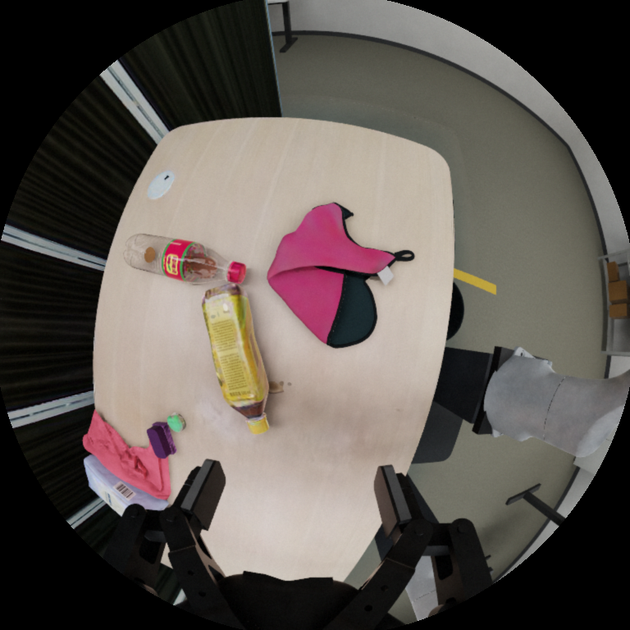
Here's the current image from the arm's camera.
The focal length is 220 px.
Q1. Estimate the distance from the camera to the clear bottle located at (191, 262).
A1. 269 mm

Q2. From where the camera stands, is point (173, 512) or the red cloth located at (148, 472) closer?
A2. point (173, 512)

Q3. Using depth, how far is the purple block located at (157, 435) from the red cloth located at (148, 472)?
A3. 155 mm

Q4. How far away does the yellow drink bottle located at (239, 387) sit from the point where this was shot?
A4. 264 mm

Q5. Does the gap between the lens and the purple block located at (157, 435) exceed 120 mm?
A5. yes

Q6. Which has more distance from the camera: point (175, 230) or point (450, 362)?
A6. point (450, 362)

Q7. From the camera, how far is point (369, 516)?
A7. 306 mm

Q8. Depth estimate for point (388, 303), please.
A8. 327 mm

